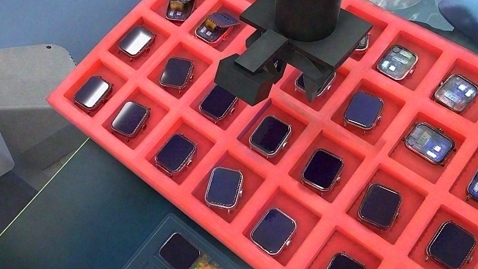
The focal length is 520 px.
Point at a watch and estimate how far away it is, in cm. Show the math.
Pixel: (207, 32)
Opposite edges: (204, 19), (228, 37)
Size in the image = √((228 - 204)² + (37 - 19)²) = 30 px
True size ≈ 3.7 cm
Distance = focal length · true size / size in the image = 520 · 3.7 / 30 = 64.1 cm
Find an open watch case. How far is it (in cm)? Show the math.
Pixel: (391, 64)
Opposite edges: (383, 55), (414, 72)
Size in the image = √((414 - 383)² + (72 - 55)²) = 35 px
True size ≈ 3.9 cm
Distance = focal length · true size / size in the image = 520 · 3.9 / 35 = 57.9 cm
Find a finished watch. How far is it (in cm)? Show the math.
Pixel: (455, 251)
Opposite edges: (439, 267), (464, 229)
Size in the image = √((464 - 439)² + (267 - 229)²) = 45 px
True size ≈ 4.5 cm
Distance = focal length · true size / size in the image = 520 · 4.5 / 45 = 52.0 cm
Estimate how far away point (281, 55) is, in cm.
48.4
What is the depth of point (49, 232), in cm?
59.7
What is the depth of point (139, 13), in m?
0.692
